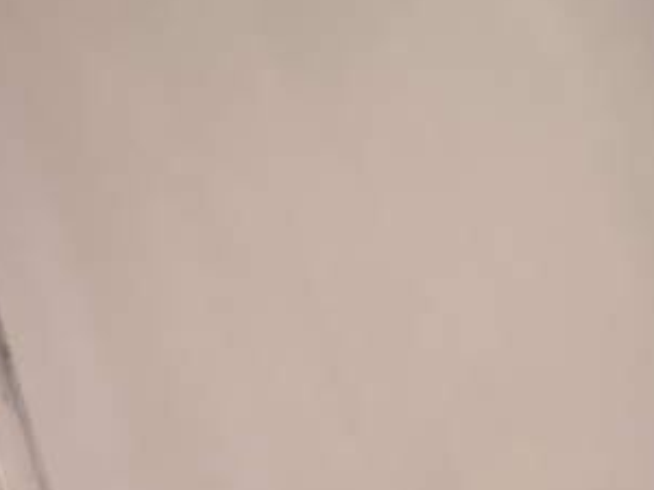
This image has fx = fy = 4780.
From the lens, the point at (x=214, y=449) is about 51.8 centimetres away.
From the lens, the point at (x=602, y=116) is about 48.1 centimetres away.
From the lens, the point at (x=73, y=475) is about 53.2 centimetres away.
